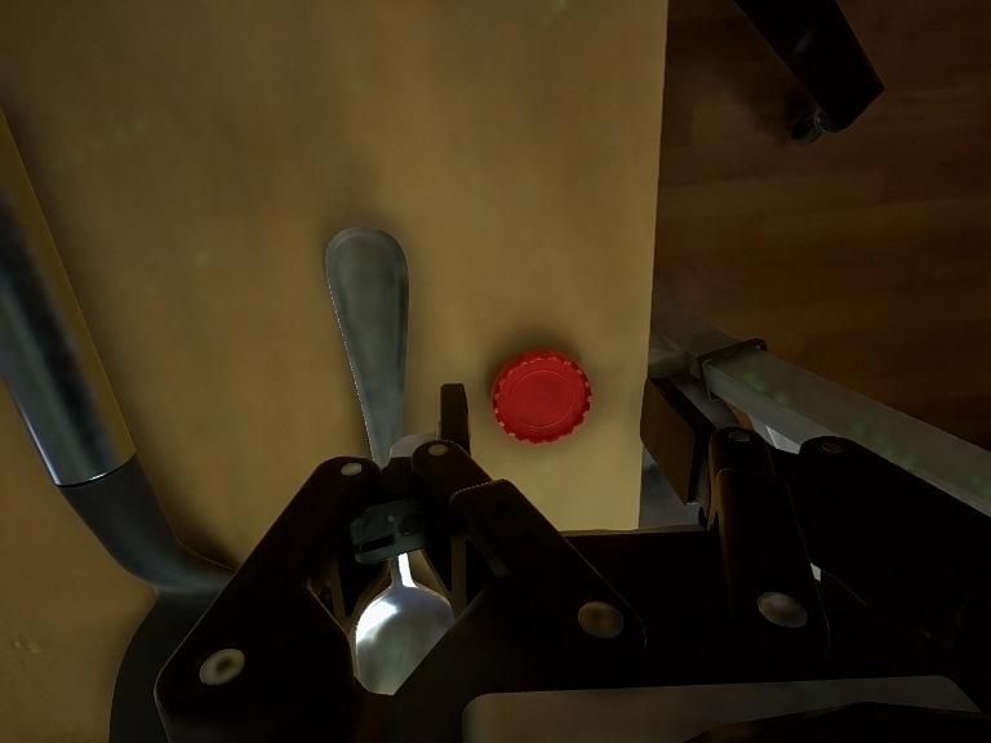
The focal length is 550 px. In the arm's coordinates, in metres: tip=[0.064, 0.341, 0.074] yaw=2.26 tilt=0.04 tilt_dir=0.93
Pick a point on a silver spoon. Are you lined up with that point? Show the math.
Silver spoon: pixel (381, 270)
Spot straight below the gripper: (549, 396)
Gap right in the image: about -0.050 m
Gap up in the image: about 0.041 m
Image right, in the arm's axes = (cos(yaw), sin(yaw)) = (cos(2.26), sin(2.26)) = (-0.636, 0.772)
Image up, in the arm's axes = (-sin(yaw), cos(yaw)) = (-0.772, -0.636)
Move = gap right * image right + gap up * image up = -0.050 * (-0.636, 0.772) + 0.041 * (-0.772, -0.636) = (0.000, -0.065) m
Goal = tip + move = (0.064, 0.341) + (0.000, -0.065) = (0.064, 0.276) m
Distance to move = sqrt(0.000^2 + (-0.065)^2) = 0.065 m
Lined up (within 0.02 m)? 0.065 >= 0.02, so no
